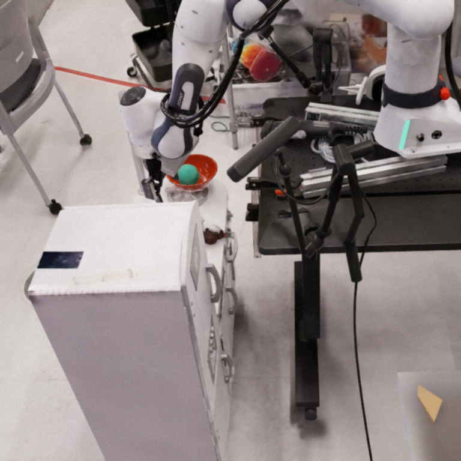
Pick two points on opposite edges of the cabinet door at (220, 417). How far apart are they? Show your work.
Actual span ≈ 25.8 cm
Opposite edges: (217, 457), (225, 353)
Apparent span = sqrt((225 - 217)^2 + (457 - 353)^2) = 104 px
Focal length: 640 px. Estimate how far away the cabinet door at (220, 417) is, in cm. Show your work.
Depth = focal length * actual span / apparent span = 640 * 25.8 / 104 = 158.8 cm
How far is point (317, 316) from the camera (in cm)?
191.7
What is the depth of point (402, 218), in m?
1.378
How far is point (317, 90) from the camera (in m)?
1.764
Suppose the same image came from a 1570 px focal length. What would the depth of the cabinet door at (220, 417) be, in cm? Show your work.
Depth = focal length * actual span / apparent span = 1570 * 25.8 / 104 = 389.5 cm
